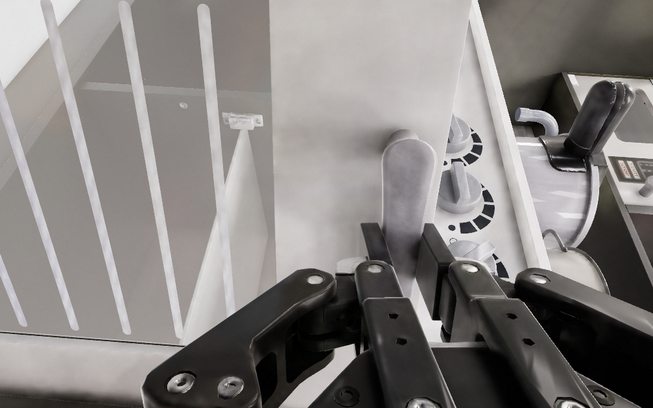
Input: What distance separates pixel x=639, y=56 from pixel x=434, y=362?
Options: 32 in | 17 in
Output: 32 in
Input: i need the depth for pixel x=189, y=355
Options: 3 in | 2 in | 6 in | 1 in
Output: 3 in
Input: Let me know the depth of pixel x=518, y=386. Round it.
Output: 3 in
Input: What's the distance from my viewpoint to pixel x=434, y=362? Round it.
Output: 3 in
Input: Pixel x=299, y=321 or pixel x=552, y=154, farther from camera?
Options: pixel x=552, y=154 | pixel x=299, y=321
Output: pixel x=552, y=154
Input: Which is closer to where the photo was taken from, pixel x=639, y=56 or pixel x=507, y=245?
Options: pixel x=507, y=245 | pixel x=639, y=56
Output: pixel x=507, y=245
